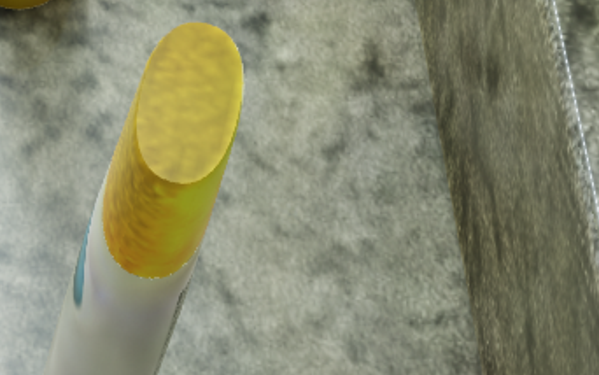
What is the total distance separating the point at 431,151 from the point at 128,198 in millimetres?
155

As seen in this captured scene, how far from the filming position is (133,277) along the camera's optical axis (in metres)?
0.456

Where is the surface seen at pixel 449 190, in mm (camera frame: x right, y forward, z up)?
(33, 582, -1)

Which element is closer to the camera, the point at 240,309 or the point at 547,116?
the point at 547,116

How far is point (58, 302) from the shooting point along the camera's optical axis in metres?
0.551

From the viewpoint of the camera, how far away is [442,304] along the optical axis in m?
0.567

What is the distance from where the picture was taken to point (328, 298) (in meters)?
0.563

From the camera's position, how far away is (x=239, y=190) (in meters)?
0.573

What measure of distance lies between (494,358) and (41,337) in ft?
0.306

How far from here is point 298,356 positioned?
554 mm

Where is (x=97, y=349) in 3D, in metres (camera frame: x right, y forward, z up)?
(-0.036, 0.477, -0.029)

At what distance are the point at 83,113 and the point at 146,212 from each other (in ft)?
0.455

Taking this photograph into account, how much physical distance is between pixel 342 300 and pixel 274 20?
7.2cm

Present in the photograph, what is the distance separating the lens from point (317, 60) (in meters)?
0.594

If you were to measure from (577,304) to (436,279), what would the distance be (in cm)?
7.6

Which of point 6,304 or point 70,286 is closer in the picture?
point 70,286

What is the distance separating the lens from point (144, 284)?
45.7 cm

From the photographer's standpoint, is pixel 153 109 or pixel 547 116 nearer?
pixel 153 109

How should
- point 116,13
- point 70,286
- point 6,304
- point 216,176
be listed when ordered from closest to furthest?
point 216,176 < point 70,286 < point 6,304 < point 116,13

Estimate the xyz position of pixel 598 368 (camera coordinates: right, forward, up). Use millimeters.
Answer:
(54, 486, -33)

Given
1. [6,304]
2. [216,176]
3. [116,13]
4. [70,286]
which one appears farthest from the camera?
[116,13]

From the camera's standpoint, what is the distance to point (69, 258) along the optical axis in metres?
0.557

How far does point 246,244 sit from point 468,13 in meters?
0.068
